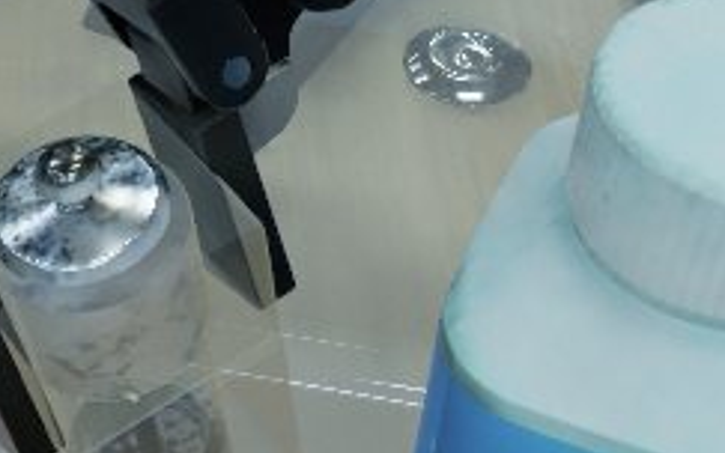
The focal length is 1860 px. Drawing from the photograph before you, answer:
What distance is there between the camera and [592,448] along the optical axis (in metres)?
0.22

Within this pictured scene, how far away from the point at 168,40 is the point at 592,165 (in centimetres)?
7.2

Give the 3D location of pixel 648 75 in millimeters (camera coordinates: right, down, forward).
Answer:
(32, -17, 210)

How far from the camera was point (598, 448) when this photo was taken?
215 millimetres

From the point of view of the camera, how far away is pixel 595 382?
0.21 metres

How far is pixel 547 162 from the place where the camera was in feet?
0.78

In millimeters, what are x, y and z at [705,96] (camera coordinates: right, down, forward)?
(38, -14, 209)

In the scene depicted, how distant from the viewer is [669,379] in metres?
0.21

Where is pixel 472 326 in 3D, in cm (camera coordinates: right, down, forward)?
(1.3, 1.2, 22.1)

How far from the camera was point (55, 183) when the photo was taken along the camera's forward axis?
10.17 inches

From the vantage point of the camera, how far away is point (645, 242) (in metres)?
0.21

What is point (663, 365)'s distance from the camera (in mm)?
212

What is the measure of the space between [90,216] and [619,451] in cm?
8.9

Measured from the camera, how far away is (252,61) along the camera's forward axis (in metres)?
0.27
